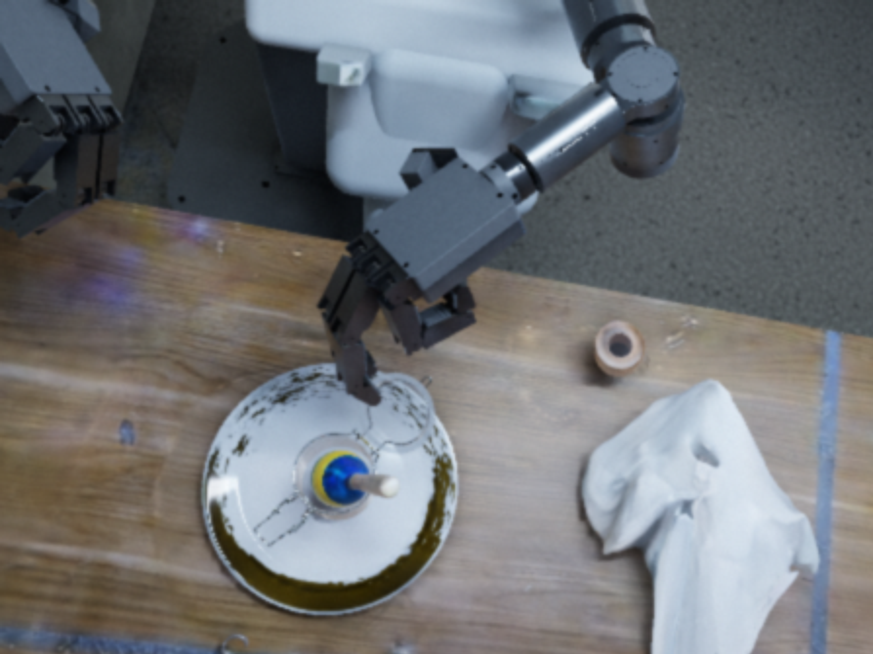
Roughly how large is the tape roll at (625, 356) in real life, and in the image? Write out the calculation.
Actual size ≈ 5.9 cm
Edges: (612, 322), (626, 374)
Apparent size = √((626 − 612)² + (374 − 322)²) = 54 px
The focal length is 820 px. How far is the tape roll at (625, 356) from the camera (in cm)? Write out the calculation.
Depth = focal length × actual size ÷ apparent size = 820 × 5.9 ÷ 54 = 89.6 cm
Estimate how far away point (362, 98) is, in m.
1.119
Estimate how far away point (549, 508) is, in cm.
90.0
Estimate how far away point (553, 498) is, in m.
0.903
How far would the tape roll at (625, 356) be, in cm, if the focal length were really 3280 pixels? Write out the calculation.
Depth = focal length × actual size ÷ apparent size = 3280 × 5.9 ÷ 54 = 358.4 cm
